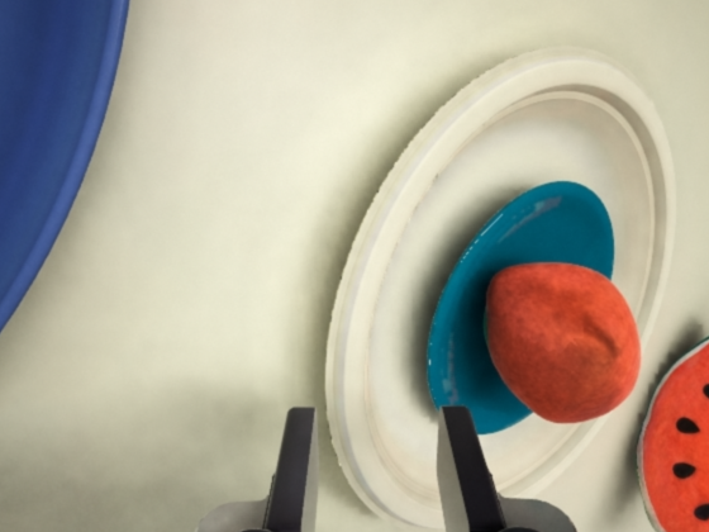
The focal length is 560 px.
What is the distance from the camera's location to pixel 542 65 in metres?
0.164

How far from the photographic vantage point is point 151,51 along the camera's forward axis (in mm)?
123

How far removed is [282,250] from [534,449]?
0.501ft

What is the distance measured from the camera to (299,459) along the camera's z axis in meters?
0.108

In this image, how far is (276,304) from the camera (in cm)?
15.8

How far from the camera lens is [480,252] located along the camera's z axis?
17.6cm

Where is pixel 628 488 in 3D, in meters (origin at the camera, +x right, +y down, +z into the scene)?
(0.164, 0.133, 0.333)

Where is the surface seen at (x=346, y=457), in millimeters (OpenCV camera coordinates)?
(-2, 58, 168)

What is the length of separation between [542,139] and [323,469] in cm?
13.7

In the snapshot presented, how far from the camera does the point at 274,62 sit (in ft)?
0.455

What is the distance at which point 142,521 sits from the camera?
0.152 m

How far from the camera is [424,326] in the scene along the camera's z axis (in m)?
0.192

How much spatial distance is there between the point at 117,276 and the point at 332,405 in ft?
0.222

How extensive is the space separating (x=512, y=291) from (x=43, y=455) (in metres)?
0.133

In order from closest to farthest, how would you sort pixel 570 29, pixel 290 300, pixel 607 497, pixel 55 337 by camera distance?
pixel 55 337
pixel 290 300
pixel 570 29
pixel 607 497

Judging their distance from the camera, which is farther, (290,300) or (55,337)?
(290,300)

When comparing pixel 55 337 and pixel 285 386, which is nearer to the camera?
pixel 55 337
